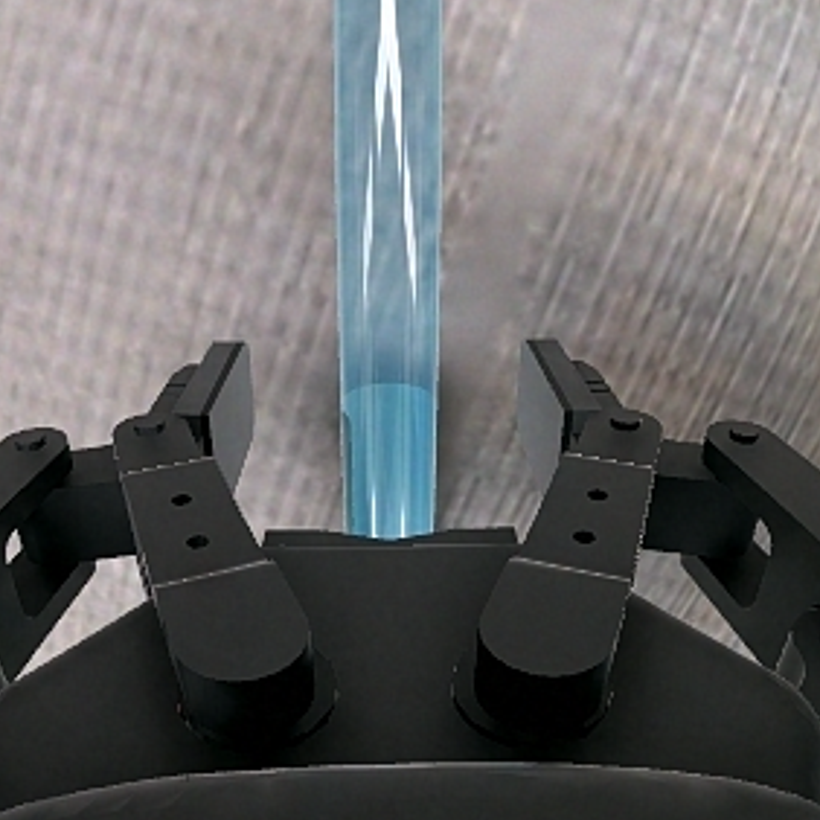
I'm the arm. In my wrist camera, how far is the toy at (376, 138) above or below where I'm pointing?
[a] up by 4.9 centimeters
[b] down by 4.9 centimeters
=> [a] up by 4.9 centimeters
What forward advance puts the fingertips level with the toy at (376, 138)?
[a] 2.2 centimeters
[b] 3.8 centimeters
=> [a] 2.2 centimeters
Please give the horizontal and the vertical move that line up the jaws with the spot at pixel (585, 117).
[a] right by 5.2 centimeters, then down by 5.3 centimeters
[b] left by 5.2 centimeters, then up by 5.3 centimeters
[c] right by 5.2 centimeters, then up by 5.3 centimeters
[d] left by 5.2 centimeters, then down by 5.3 centimeters
=> [c] right by 5.2 centimeters, then up by 5.3 centimeters
How far past the fingertips, in the pointing direction, is the spot at pixel (585, 117)?
[a] 5.0 centimeters
[b] 9.9 centimeters
=> [a] 5.0 centimeters
